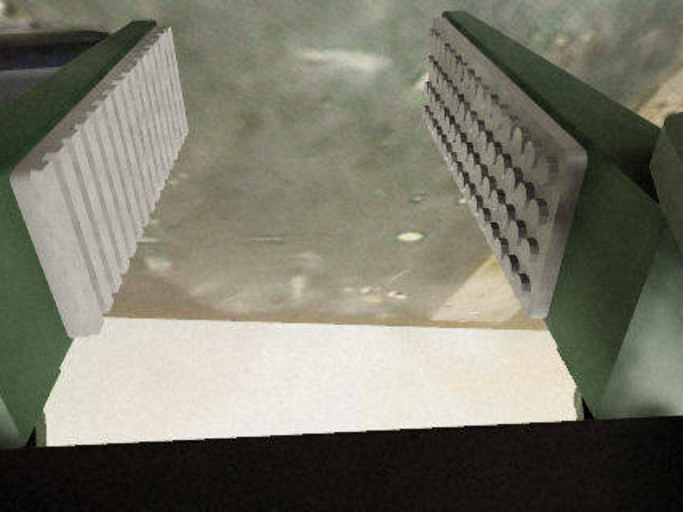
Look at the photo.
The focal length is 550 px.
How far is the point at (x=442, y=87) from me, looking through this camera? Answer in inches. Answer: 4.0 inches
What's the depth to the point at (x=451, y=304)? Answer in inches. Answer: 13.3 inches
Depth reading at the point at (x=373, y=196)? Answer in inches. Answer: 9.1 inches
Work out which of the point at (x=95, y=239) and the point at (x=245, y=509) is closer to the camera. Answer: The point at (x=245, y=509)
How far is the point at (x=107, y=4) from me, looking through this camera? Answer in inches. Answer: 5.7 inches
What depth does the camera see the point at (x=16, y=68) at? Answer in inches. Answer: 5.7 inches
